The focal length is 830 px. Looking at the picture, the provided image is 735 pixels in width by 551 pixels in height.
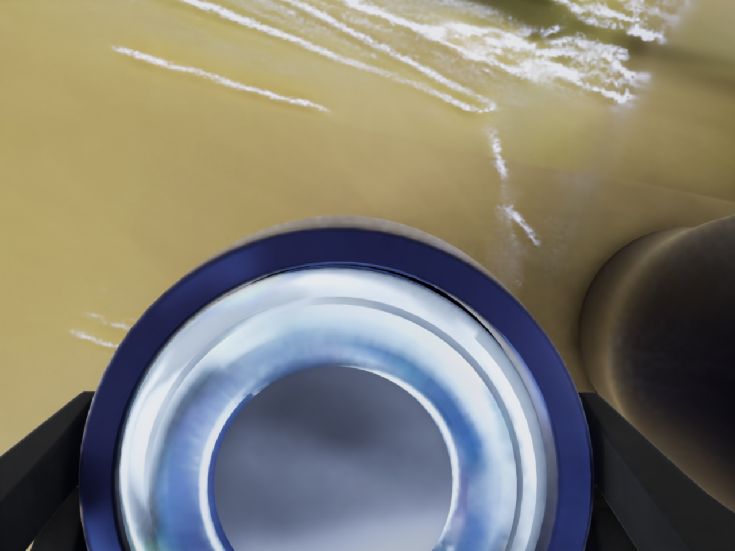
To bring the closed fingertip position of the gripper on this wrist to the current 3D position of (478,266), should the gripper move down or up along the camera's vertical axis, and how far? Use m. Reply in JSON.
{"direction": "up", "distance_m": 0.025}

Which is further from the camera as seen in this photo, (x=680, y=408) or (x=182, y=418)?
(x=680, y=408)

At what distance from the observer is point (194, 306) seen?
0.11 meters

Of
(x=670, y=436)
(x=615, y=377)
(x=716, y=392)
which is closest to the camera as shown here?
(x=716, y=392)

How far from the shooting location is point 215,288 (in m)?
0.11

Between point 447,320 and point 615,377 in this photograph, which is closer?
point 447,320

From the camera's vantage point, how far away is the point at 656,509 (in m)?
0.10

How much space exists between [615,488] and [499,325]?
2.7cm

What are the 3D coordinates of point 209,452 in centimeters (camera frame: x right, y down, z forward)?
(-2.1, 2.4, 11.2)

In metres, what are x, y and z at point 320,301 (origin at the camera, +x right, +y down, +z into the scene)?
(-0.006, 0.004, 0.112)

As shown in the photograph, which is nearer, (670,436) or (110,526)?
(110,526)

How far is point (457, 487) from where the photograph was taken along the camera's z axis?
0.11m

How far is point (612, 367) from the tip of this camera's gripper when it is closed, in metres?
0.12

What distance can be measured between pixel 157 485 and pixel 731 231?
0.15 metres

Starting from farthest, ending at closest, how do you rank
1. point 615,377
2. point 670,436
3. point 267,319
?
1. point 615,377
2. point 670,436
3. point 267,319

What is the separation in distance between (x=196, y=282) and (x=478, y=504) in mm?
49

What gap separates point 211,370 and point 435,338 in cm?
3.1

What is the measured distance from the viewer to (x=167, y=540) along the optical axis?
0.11 m

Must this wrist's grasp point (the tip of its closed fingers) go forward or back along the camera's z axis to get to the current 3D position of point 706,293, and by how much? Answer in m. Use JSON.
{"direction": "forward", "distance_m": 0.047}

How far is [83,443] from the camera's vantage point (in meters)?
0.11

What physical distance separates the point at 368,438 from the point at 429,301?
0.02 metres

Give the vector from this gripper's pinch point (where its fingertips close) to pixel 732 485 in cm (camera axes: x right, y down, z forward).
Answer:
(7.6, 1.8, 2.6)

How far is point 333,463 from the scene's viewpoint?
0.11 meters

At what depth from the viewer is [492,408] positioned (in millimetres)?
112

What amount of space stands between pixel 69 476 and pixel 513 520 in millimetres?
63

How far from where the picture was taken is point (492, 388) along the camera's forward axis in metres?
0.11

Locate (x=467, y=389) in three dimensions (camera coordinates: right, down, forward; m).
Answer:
(0.014, 0.015, 0.112)
